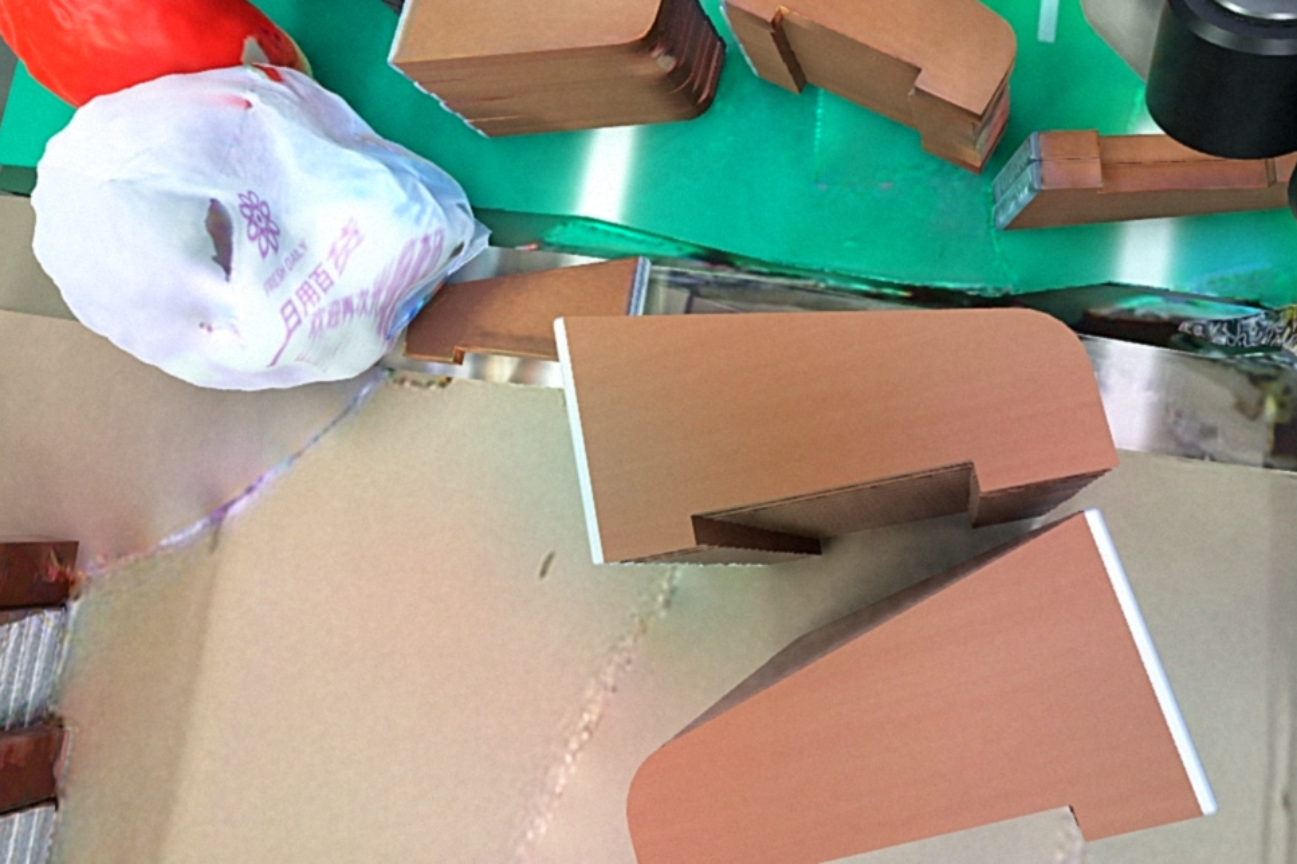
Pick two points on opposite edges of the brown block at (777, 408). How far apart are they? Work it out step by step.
Actual size ≈ 15.4 cm
Opposite edges: (572, 442), (1089, 357)
Apparent size = √((1089 − 572)² + (442 − 357)²) = 524 px
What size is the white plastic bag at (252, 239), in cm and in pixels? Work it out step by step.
Actual size ≈ 22.2 cm
Opposite edges: (75, 113), (396, 341)
Apparent size = √((396 − 75)² + (341 − 113)²) = 394 px
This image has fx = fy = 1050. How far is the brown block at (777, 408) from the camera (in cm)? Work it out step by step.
Distance = focal length × actual size / apparent size = 1050 × 15.4 / 524 = 30.9 cm
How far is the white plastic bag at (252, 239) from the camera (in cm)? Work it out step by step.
Distance = focal length × actual size / apparent size = 1050 × 22.2 / 394 = 59.2 cm
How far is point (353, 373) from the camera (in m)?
0.665
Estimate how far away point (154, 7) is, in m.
0.622
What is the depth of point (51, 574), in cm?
73.1
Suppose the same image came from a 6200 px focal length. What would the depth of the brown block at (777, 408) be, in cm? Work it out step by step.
Distance = focal length × actual size / apparent size = 6200 × 15.4 / 524 = 182.2 cm
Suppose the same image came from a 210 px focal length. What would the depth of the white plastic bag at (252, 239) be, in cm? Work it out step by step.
Distance = focal length × actual size / apparent size = 210 × 22.2 / 394 = 11.8 cm
